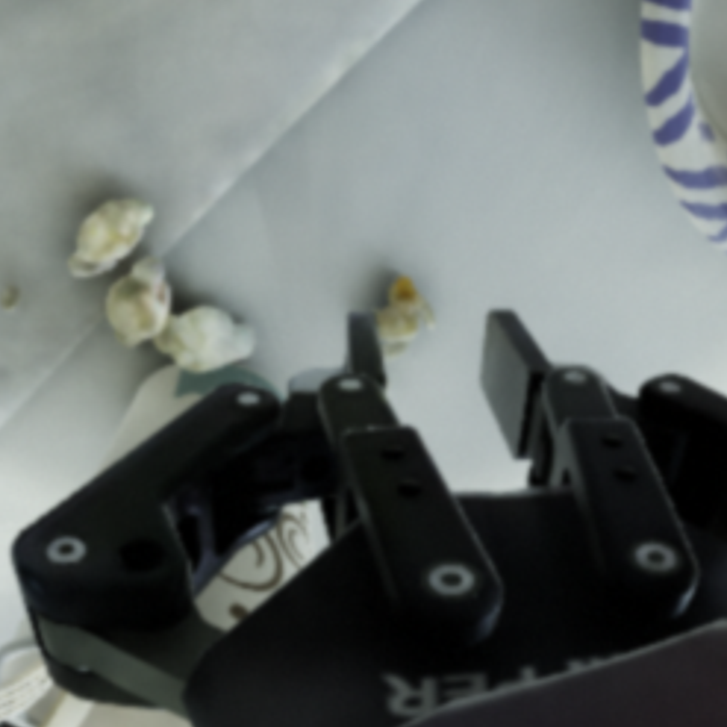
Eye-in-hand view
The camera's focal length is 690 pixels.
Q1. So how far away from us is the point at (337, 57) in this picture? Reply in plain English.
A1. 16.4 centimeters or so.

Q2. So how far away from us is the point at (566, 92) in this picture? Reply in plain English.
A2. It's about 17.6 centimeters away.

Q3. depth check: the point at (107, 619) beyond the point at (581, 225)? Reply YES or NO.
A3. NO.

